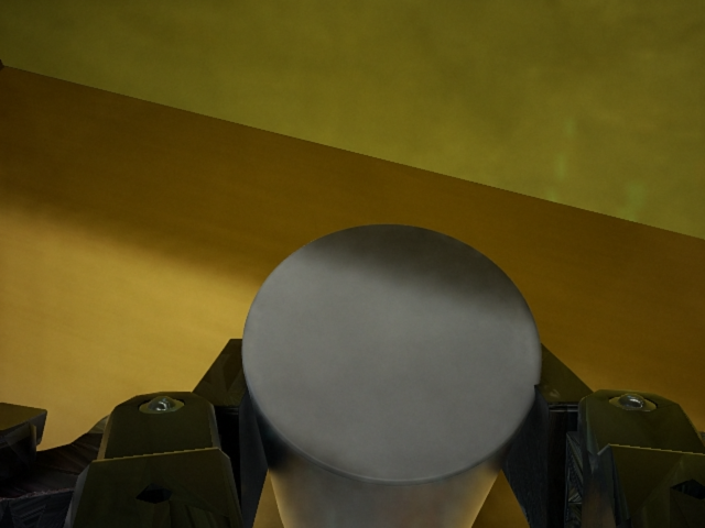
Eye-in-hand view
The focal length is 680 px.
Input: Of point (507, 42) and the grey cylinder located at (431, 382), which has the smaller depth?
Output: the grey cylinder located at (431, 382)
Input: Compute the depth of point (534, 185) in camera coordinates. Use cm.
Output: about 20.6 cm
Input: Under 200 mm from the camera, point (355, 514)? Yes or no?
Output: yes
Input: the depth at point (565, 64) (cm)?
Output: about 17.2 cm
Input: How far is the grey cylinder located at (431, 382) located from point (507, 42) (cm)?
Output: about 11.2 cm
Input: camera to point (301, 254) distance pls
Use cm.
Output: about 10.6 cm
